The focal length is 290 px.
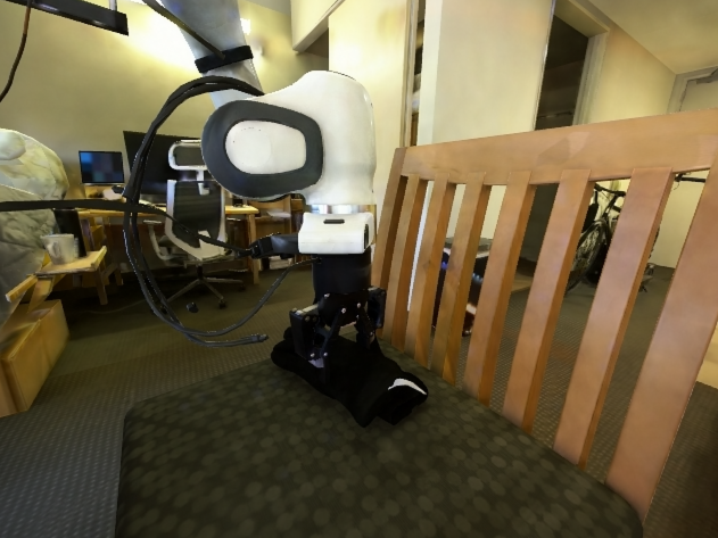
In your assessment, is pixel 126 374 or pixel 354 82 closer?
pixel 354 82

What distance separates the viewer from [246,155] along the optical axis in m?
0.268

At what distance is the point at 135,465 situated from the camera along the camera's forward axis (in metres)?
0.320

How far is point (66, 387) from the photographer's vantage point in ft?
4.931

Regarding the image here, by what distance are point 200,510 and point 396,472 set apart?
18.4 cm

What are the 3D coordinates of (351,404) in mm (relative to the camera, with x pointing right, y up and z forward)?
(-7, -154, 337)

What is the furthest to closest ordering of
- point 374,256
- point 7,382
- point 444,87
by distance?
point 444,87
point 7,382
point 374,256

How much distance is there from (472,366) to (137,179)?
17.69 inches

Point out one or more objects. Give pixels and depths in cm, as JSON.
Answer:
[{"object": "white mug", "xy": [57, 242], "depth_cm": 143.9}]

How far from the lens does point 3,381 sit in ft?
4.233

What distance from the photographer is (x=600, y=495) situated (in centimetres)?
28.1

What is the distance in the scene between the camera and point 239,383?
17.40 inches

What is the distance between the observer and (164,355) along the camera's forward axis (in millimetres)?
1774

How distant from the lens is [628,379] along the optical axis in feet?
5.120

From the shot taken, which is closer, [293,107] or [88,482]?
[293,107]

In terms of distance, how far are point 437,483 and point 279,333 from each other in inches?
73.27

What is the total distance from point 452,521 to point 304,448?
0.531 feet

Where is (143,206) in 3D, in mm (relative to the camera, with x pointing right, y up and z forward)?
(-184, 54, 259)
